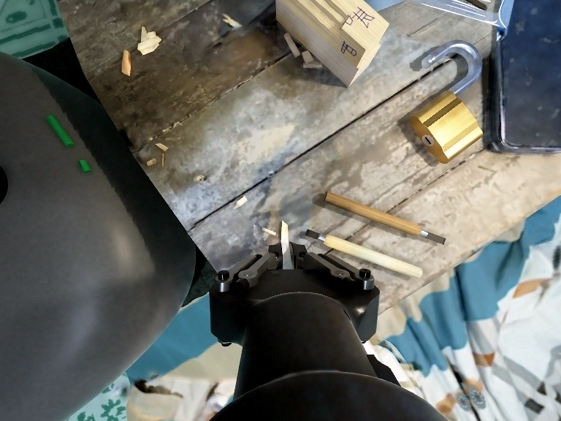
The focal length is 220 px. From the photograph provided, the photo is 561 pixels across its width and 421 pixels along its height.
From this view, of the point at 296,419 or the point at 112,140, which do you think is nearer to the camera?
the point at 296,419

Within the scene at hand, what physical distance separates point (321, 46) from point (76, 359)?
43.1 centimetres

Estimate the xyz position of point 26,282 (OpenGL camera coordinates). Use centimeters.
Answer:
(-27.5, -7.8, -24.1)

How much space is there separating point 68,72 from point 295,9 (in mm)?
586

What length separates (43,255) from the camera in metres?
0.24

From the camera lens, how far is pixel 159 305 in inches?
12.29

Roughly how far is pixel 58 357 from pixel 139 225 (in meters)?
0.16

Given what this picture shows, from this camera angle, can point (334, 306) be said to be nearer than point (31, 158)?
Yes

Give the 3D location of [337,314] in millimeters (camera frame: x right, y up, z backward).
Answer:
(22, -40, -85)

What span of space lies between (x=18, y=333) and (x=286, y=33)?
0.43m

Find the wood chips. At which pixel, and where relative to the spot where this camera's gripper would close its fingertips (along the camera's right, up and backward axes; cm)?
(150,38), offset (-14.2, 21.7, 0.2)

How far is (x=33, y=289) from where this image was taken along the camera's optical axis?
0.24 metres

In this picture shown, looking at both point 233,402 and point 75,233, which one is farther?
point 75,233

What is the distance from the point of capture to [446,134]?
0.736ft

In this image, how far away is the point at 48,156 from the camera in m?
0.25

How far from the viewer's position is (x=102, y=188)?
27.1cm

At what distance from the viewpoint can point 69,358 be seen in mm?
248

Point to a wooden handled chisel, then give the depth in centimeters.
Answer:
(387, 220), 22.8 centimeters

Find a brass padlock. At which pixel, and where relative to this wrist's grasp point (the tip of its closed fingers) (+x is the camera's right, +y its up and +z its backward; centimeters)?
[443, 137], offset (16.0, 10.9, 1.2)

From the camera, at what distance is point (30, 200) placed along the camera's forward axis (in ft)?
0.80
